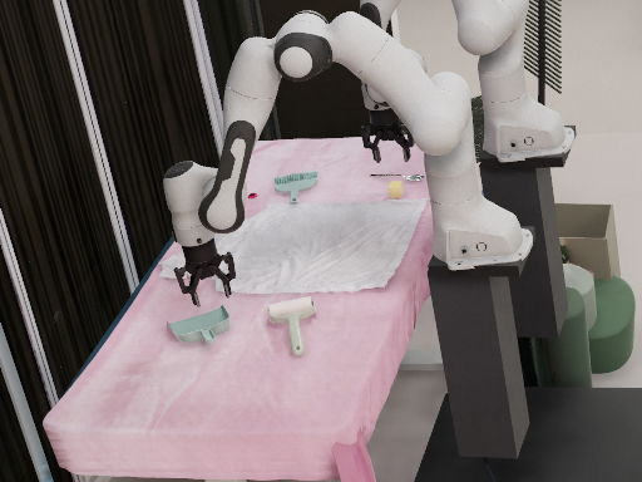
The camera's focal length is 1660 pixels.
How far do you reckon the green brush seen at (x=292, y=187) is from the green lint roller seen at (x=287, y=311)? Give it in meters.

0.67 meters

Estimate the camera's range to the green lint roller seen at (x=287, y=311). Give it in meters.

3.88 meters

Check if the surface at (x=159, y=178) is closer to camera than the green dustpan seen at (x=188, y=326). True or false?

False

